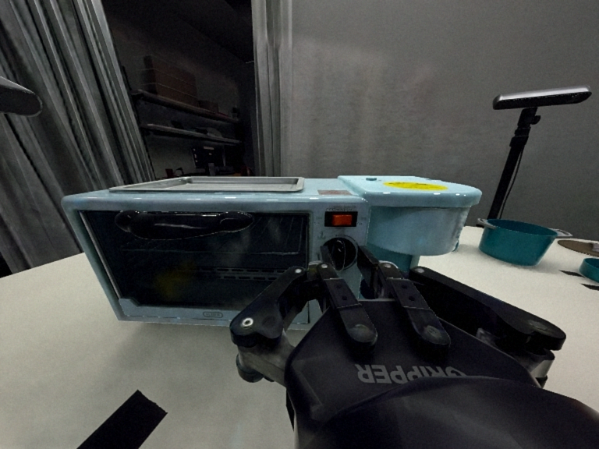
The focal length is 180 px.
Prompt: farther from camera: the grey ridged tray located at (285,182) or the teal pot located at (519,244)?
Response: The teal pot is further.

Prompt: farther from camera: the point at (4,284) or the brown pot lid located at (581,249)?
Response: The brown pot lid located at (581,249) is further.

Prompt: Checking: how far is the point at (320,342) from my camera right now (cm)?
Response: The camera is 6.9 centimeters from the point at (320,342).

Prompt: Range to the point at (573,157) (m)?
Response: 0.683 meters.

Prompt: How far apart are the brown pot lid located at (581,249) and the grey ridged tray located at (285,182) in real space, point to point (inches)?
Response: I get 32.4 inches.

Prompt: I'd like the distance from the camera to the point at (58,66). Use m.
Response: Looks like 1.024 meters.

